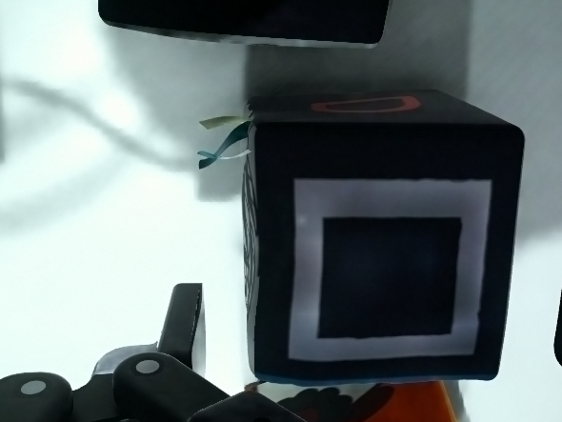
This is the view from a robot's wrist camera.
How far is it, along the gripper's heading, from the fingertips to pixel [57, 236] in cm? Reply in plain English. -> Around 9.5 cm forward.
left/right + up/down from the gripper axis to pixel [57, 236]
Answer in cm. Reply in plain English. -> Shift 11.0 cm left and 1.9 cm down.
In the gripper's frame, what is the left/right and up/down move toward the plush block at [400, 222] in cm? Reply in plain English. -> Correction is 1.0 cm right and 1.5 cm up.
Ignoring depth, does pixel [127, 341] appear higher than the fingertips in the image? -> No.
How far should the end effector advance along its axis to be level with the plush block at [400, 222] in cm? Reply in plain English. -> That'd be 1.3 cm.
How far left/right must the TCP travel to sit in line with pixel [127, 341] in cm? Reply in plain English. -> 8.3 cm left.
